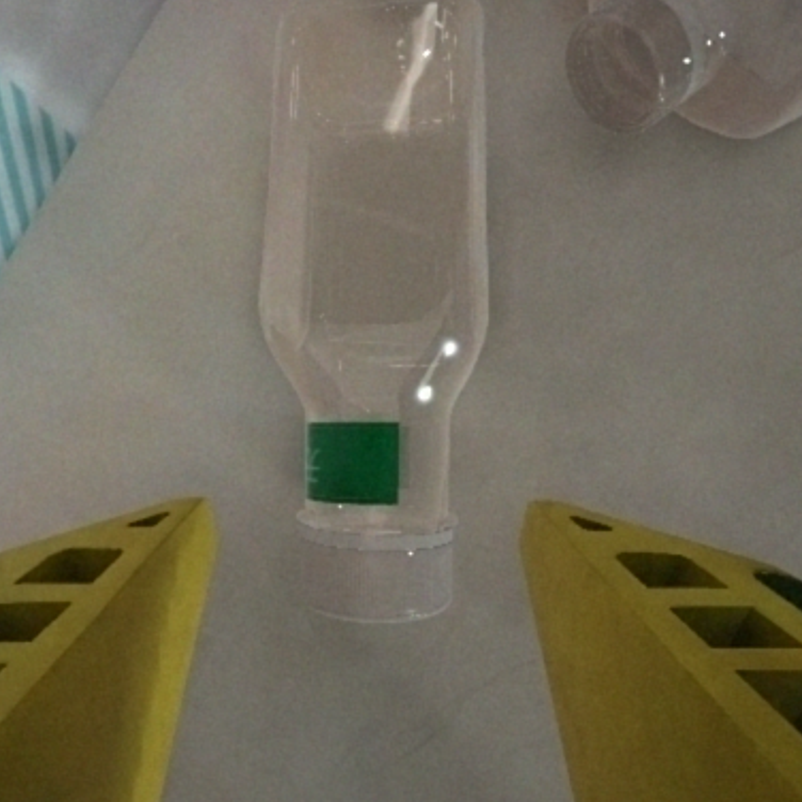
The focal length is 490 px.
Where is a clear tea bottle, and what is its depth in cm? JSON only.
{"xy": [361, 116], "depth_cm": 12.2}
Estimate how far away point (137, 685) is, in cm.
6.8
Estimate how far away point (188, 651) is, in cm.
8.7
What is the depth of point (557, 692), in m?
0.081
